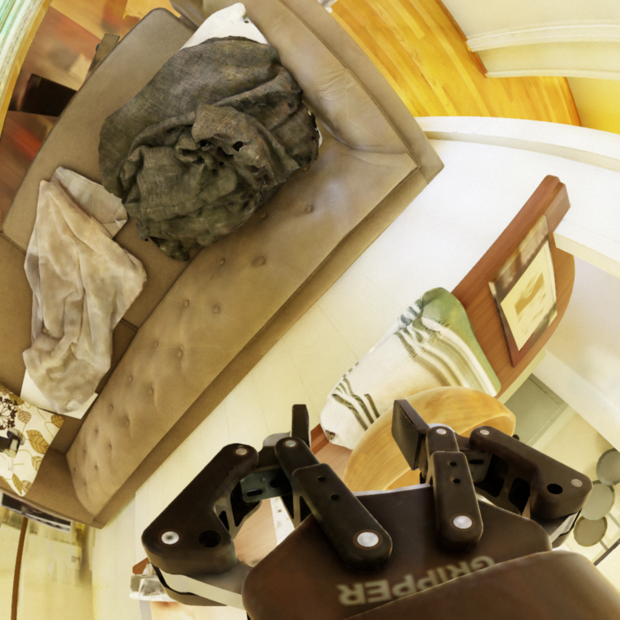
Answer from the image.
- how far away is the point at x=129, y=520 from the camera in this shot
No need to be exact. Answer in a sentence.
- The camera is separated from the point at x=129, y=520 by 87 cm.
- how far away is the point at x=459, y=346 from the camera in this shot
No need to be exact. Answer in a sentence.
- The camera is separated from the point at x=459, y=346 by 42 cm.
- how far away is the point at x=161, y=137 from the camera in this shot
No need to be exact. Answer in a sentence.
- The camera is separated from the point at x=161, y=137 by 49 cm.
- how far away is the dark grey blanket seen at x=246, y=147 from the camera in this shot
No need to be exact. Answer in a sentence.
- The camera is separated from the dark grey blanket seen at x=246, y=147 by 48 cm.
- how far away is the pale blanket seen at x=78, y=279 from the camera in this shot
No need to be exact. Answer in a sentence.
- The camera is separated from the pale blanket seen at x=78, y=279 by 70 cm.
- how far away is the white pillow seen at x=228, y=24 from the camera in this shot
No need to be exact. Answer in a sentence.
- The camera is separated from the white pillow seen at x=228, y=24 by 39 cm.
